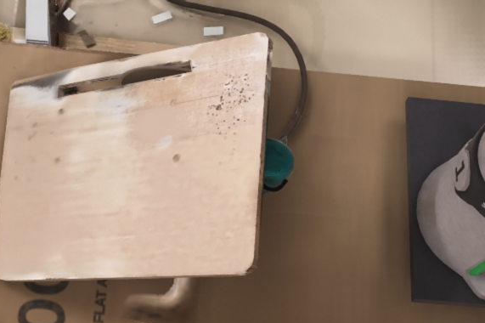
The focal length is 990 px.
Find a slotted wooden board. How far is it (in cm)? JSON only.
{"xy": [200, 174], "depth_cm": 90.9}
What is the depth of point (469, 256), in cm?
102.5
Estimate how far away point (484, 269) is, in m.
1.03
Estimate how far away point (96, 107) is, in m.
1.01
